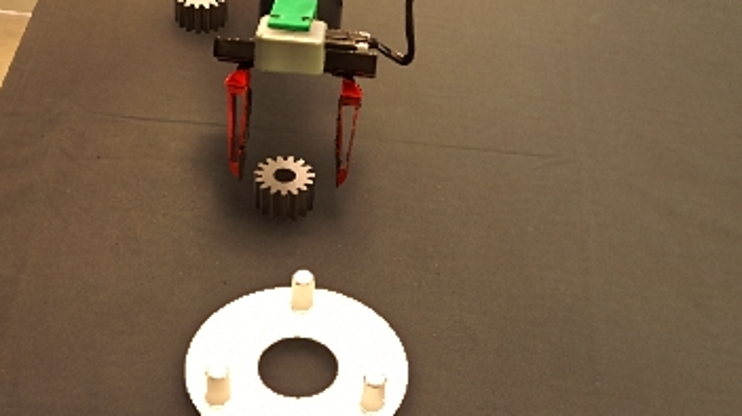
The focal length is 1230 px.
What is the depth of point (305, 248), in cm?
85.4
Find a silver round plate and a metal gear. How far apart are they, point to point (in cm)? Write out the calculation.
Silver round plate: pixel (227, 355), depth ≈ 77.0 cm
Metal gear: pixel (197, 11), depth ≈ 99.0 cm
Gap in the image plane ≈ 27.7 cm
Depth gap = 99.0 − 77.0 = 22.0 cm
Total distance = √(gap in the image plane² + depth gap²) = √(27.7² + 22.0²) = 35.4 cm
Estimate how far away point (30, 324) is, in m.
0.778
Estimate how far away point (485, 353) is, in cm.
80.9
